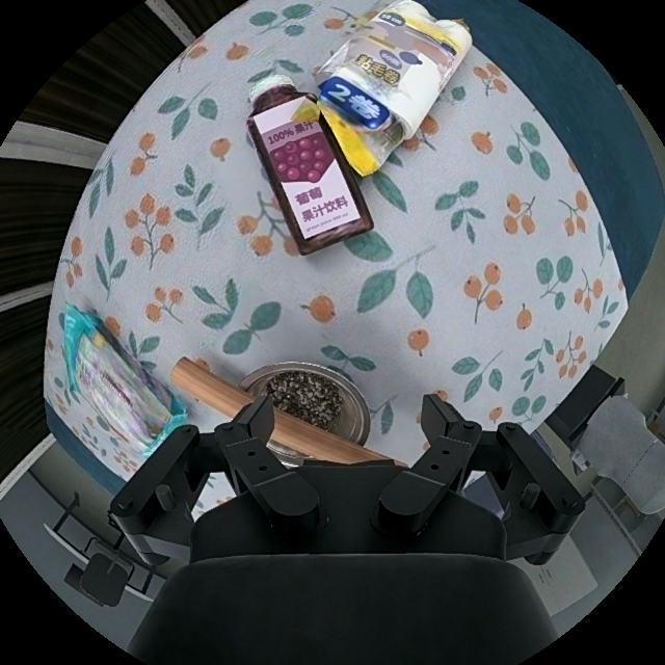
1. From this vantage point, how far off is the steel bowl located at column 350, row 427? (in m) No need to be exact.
Approx. 0.25 metres
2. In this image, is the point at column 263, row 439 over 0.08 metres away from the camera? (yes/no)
Yes
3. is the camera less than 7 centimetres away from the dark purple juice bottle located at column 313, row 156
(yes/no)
No
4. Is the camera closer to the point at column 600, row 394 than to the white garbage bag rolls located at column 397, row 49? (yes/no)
No
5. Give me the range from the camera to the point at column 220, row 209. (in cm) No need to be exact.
Approx. 21 centimetres
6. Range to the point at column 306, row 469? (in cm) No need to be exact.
Approx. 8 centimetres
